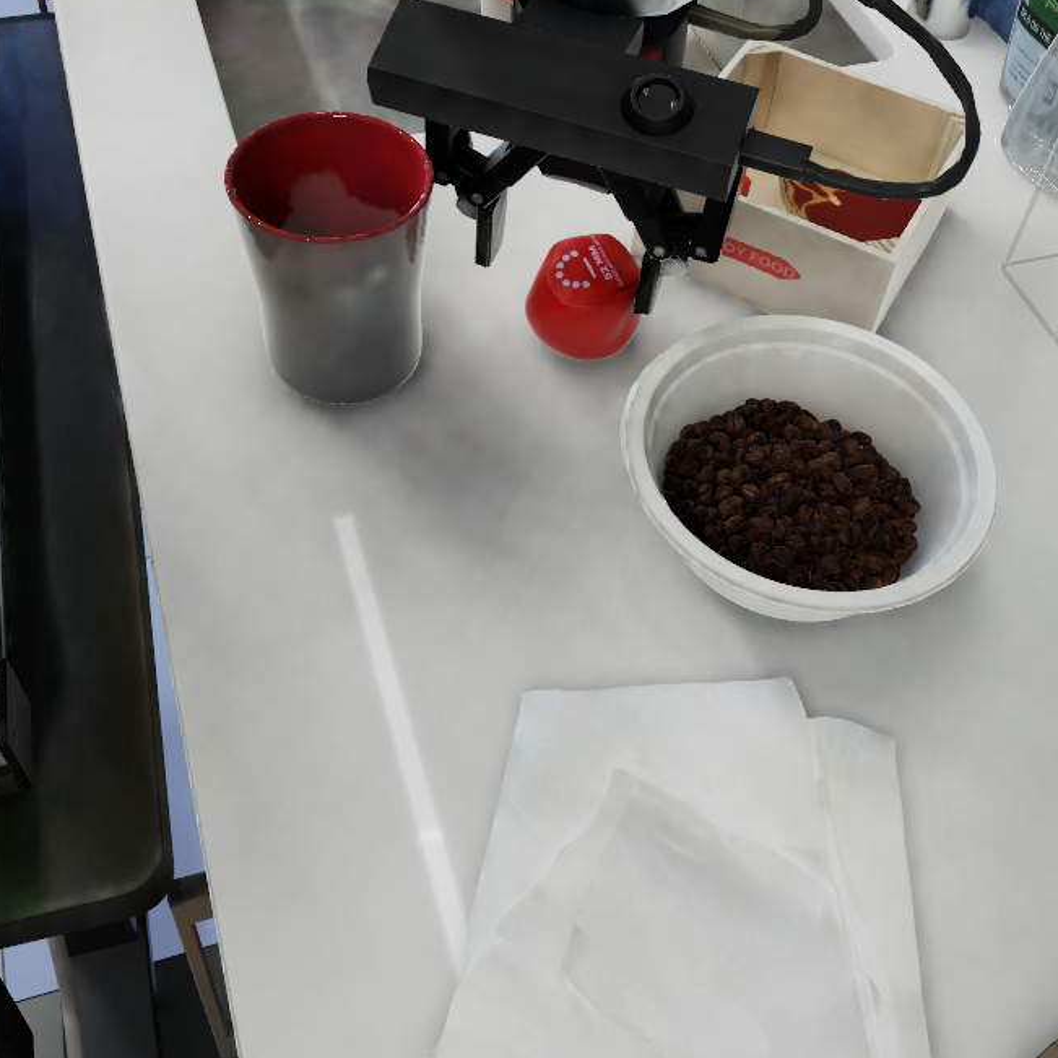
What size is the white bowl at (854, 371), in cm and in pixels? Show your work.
True size ≈ 15.3 cm
Opposite edges: (637, 496), (984, 432)
Size in pixels = √((984 - 637)² + (496 - 432)²) = 353 px
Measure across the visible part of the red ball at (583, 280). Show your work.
True size ≈ 6.0 cm
Opposite edges: (583, 235), (583, 360)
Size in pixels = 360 - 235 = 125 px
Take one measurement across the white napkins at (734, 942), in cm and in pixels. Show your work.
True size ≈ 16.0 cm
Opposite edges: (466, 957), (914, 932)
Size in pixels = √((914 - 466)² + (957 - 932)²) = 449 px
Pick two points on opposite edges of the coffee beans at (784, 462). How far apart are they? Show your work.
True size ≈ 3.9 cm
Opposite edges: (734, 451), (820, 471)
Size in pixels = √((820 - 734)² + (471 - 451)²) = 88 px
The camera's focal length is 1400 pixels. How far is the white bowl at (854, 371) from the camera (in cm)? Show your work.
Depth = focal length × true size / size in pixels = 1400 × 15.3 / 353 = 60.7 cm
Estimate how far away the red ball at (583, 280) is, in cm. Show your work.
Depth = focal length × true size / size in pixels = 1400 × 6.0 / 125 = 67.2 cm
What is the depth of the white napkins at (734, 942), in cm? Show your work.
Depth = focal length × true size / size in pixels = 1400 × 16.0 / 449 = 49.9 cm
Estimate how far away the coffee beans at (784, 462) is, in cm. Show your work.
Depth = focal length × true size / size in pixels = 1400 × 3.9 / 88 = 62.0 cm
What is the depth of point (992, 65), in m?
0.868
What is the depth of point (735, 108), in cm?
47.6
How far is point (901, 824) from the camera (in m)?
0.525
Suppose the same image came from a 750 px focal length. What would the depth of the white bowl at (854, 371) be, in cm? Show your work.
Depth = focal length × true size / size in pixels = 750 × 15.3 / 353 = 32.5 cm
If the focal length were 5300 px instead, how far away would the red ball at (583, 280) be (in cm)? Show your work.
Depth = focal length × true size / size in pixels = 5300 × 6.0 / 125 = 254.4 cm
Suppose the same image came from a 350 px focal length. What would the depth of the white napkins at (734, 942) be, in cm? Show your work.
Depth = focal length × true size / size in pixels = 350 × 16.0 / 449 = 12.5 cm
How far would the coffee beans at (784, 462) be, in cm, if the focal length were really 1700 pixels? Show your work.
Depth = focal length × true size / size in pixels = 1700 × 3.9 / 88 = 75.3 cm
